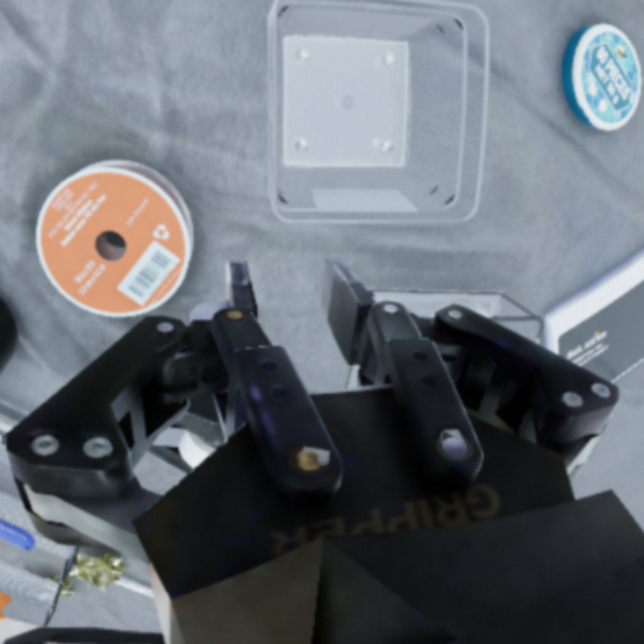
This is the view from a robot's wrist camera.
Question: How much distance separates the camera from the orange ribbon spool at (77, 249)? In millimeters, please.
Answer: 257

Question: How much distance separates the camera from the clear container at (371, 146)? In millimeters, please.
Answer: 260

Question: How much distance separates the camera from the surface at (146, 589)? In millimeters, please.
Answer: 492

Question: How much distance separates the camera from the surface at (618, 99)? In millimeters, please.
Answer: 285

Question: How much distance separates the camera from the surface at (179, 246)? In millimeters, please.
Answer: 268

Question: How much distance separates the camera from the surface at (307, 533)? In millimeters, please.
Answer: 70

